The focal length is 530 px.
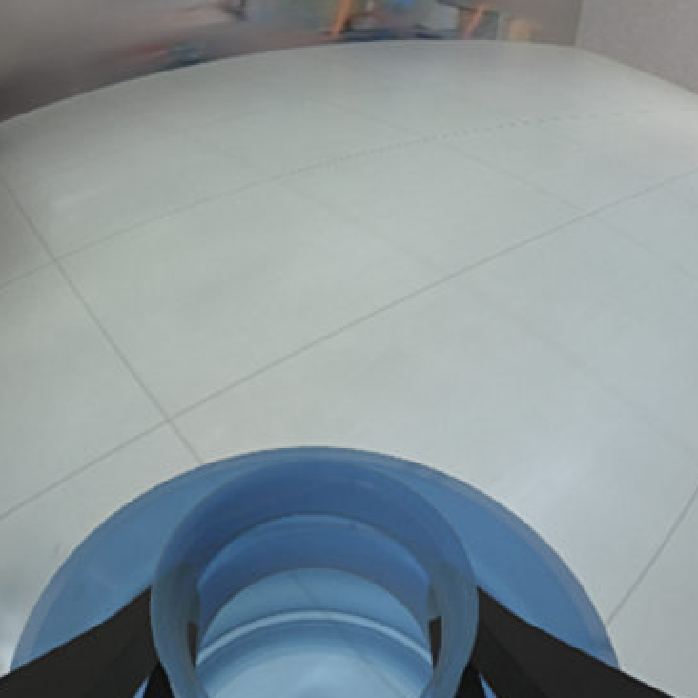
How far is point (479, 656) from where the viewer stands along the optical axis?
0.246 feet

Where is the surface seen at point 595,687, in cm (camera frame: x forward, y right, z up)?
(5.3, 3.2, -4.2)

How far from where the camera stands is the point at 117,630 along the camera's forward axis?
2.69 inches

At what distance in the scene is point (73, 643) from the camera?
62mm

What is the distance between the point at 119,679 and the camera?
0.06 metres

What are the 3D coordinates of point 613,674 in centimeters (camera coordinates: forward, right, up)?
(5.5, 3.6, -4.2)

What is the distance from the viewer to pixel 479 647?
76 mm

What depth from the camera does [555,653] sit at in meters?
0.06

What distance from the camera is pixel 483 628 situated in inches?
2.95

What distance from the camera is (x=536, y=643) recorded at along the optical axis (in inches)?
2.63

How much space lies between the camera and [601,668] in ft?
0.19
